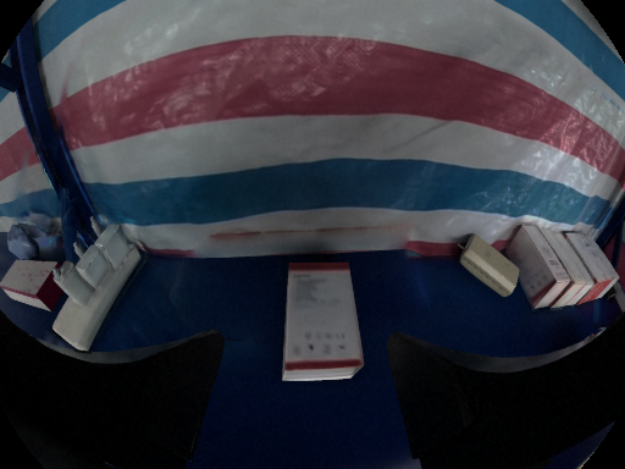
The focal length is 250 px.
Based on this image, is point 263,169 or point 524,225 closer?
point 263,169

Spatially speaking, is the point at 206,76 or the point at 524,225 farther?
the point at 524,225

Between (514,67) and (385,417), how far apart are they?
1.297ft

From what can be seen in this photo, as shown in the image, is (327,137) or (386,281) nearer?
(327,137)

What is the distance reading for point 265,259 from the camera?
0.342m

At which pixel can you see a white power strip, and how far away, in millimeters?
(115,268), 276 millimeters

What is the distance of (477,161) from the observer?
25.4 centimetres

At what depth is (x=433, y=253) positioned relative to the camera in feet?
1.146

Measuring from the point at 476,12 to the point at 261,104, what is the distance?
234 millimetres

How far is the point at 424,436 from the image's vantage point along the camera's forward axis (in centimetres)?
6.0

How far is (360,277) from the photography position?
1.056 feet

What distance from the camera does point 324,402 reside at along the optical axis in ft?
0.675

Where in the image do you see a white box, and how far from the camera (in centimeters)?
[315,338], 21.3 centimeters

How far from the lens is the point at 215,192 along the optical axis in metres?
0.260

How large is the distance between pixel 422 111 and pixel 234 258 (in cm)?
30.4

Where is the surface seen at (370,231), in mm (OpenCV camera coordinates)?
(80, -4, 331)

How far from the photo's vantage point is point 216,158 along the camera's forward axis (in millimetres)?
231

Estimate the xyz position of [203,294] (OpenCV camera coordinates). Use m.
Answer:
(-0.144, 0.079, 0.294)

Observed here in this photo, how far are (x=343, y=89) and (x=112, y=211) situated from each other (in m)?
0.364
